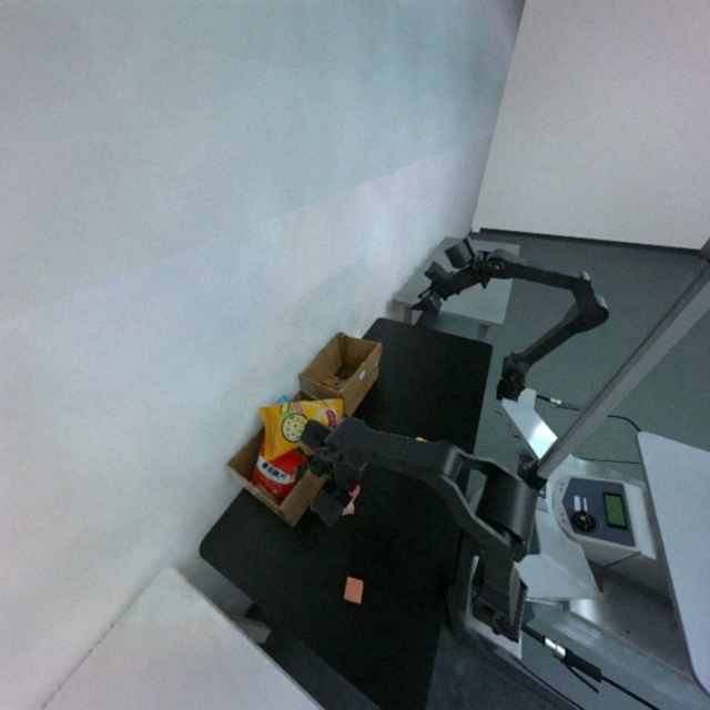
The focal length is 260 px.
How far does the camera sit from the brown cardboard box at [347, 351], in centimeters? Format: JSON
Answer:
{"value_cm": 108.9}
How far away from the viewer does pixel [174, 100] sit, in centimeters? Format: JSON
Answer:
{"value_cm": 38.6}
Based on this photo, what's the distance between pixel [553, 527] and the brown cardboard box at [347, 351], in centimeters? Format: JSON
Answer:
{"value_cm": 81.1}
Compute the norm of the vector from pixel [244, 676] to pixel [174, 100]. Measure in centimeters. Format: JSON
Answer:
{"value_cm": 95.9}
i need the depth for pixel [505, 374]
Measure in centimeters. Format: JSON
Answer:
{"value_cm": 82.0}
